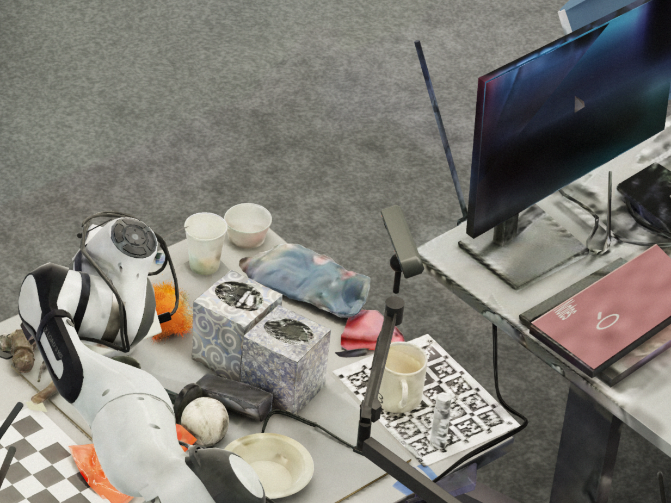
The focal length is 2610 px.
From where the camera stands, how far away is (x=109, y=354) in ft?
15.036

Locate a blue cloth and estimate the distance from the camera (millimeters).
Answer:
(286, 275), 4767 millimeters

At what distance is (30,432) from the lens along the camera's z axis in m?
4.443

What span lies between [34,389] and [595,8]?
1596 millimetres

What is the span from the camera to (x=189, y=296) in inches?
186.58

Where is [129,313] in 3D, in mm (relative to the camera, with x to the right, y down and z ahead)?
(-284, 86, 3608)

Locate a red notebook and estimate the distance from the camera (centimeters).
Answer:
[647, 293], 478.2 centimeters

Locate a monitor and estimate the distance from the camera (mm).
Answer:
(585, 80), 4702 mm

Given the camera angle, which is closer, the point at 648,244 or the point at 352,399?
the point at 352,399

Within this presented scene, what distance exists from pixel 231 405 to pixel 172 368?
152 millimetres

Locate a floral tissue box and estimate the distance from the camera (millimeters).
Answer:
(289,362), 4442 millimeters

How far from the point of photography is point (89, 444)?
14.483 ft

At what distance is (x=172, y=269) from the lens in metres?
3.828

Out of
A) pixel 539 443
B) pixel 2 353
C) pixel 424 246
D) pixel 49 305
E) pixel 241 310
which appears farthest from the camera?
pixel 539 443

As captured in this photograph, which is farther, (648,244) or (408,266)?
(648,244)

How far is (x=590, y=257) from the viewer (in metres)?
4.921

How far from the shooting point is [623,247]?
4.953 meters

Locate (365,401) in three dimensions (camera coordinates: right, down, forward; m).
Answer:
(0.044, 0.222, 3.859)

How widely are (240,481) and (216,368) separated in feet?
4.139

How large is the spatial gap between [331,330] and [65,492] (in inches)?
24.78

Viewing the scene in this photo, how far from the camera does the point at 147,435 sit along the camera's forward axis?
3.347m
